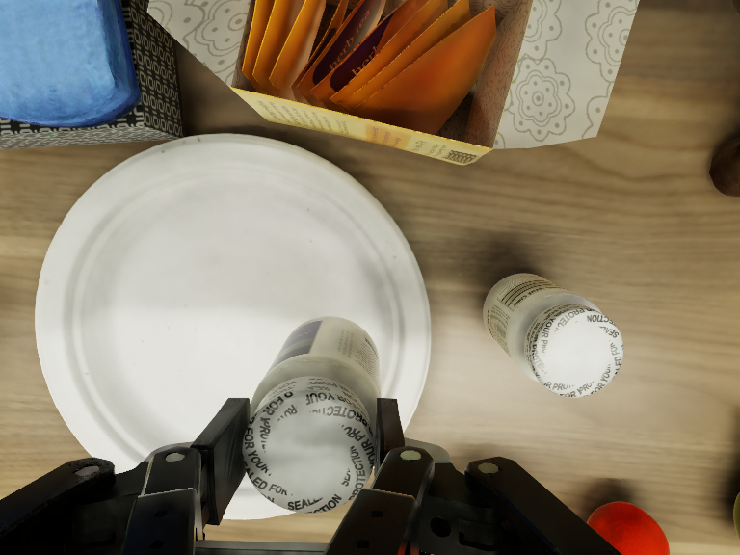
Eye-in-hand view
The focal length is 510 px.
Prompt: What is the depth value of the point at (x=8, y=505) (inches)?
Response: around 4.1 inches

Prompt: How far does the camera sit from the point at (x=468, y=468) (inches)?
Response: around 4.6 inches

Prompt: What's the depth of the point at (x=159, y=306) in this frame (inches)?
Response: around 11.6 inches

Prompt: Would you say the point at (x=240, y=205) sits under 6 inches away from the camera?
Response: no

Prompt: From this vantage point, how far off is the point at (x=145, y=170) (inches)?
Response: around 10.4 inches

